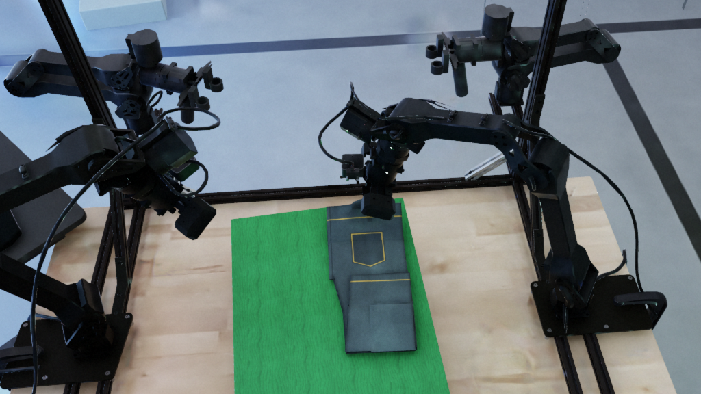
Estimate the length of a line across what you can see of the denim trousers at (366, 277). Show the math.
Real size: about 14.6 cm
Edge pixels: (333, 281), (409, 272)
Size in pixels = sqrt((409 - 333)^2 + (281 - 272)^2) = 77 px
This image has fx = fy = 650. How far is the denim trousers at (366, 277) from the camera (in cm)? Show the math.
Depth = focal length * real size / size in pixels = 650 * 14.6 / 77 = 123.2 cm
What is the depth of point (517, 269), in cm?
138.3
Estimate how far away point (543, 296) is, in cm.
131.1
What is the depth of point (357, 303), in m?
1.197
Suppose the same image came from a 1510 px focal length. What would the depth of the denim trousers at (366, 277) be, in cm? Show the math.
Depth = focal length * real size / size in pixels = 1510 * 14.6 / 77 = 286.3 cm
